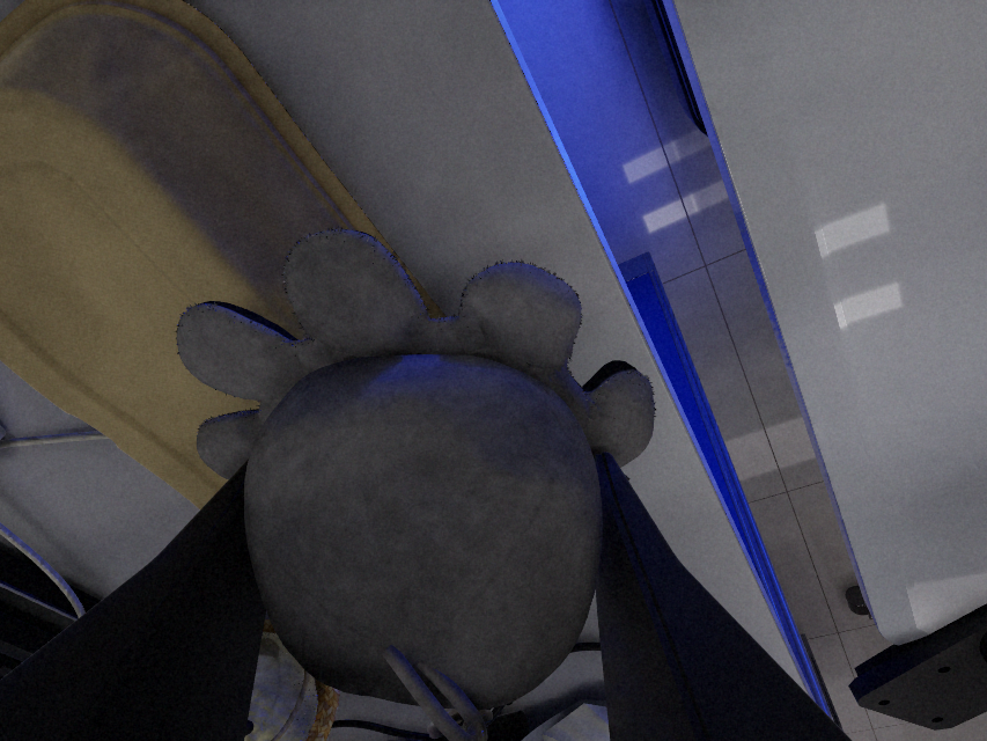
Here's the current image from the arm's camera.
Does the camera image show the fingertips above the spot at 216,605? yes
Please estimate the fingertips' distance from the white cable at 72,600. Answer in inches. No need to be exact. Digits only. 11
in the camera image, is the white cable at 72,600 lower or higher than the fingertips lower
